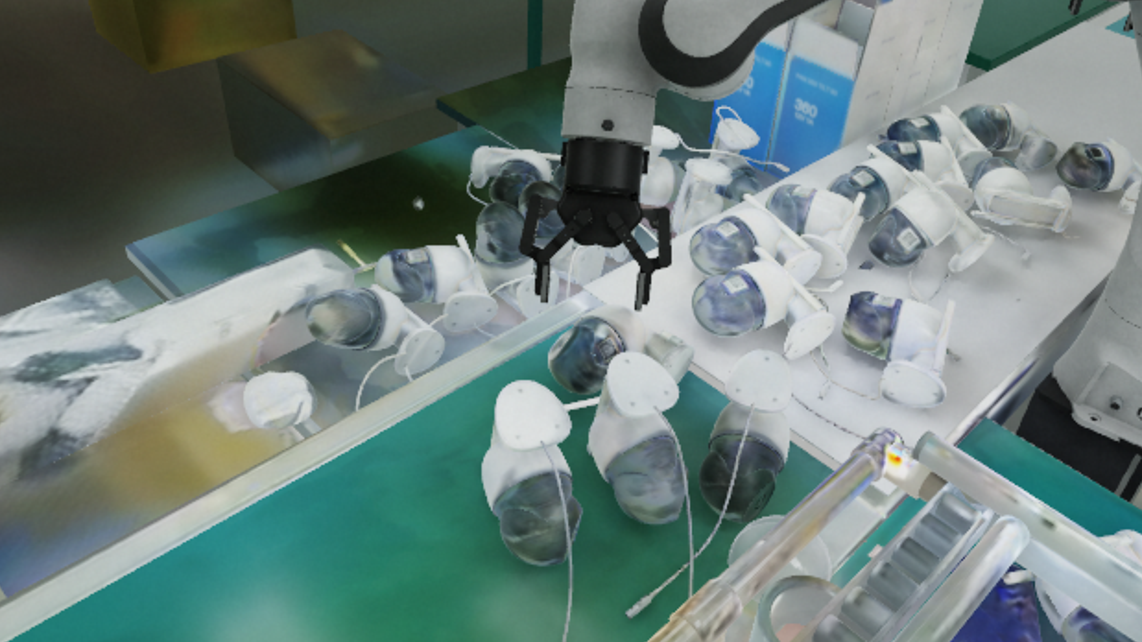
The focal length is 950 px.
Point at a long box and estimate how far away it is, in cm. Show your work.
Position in the image: (83, 369)
Endpoints: (137, 313), (179, 403)
Apparent span = sqrt((179 - 137)^2 + (403 - 313)^2) = 99 px
Real span ≈ 12.6 cm
Depth = focal length * real span / apparent span = 950 * 12.6 / 99 = 120.9 cm
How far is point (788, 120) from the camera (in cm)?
180.1
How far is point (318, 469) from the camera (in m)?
1.028
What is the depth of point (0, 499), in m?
1.078
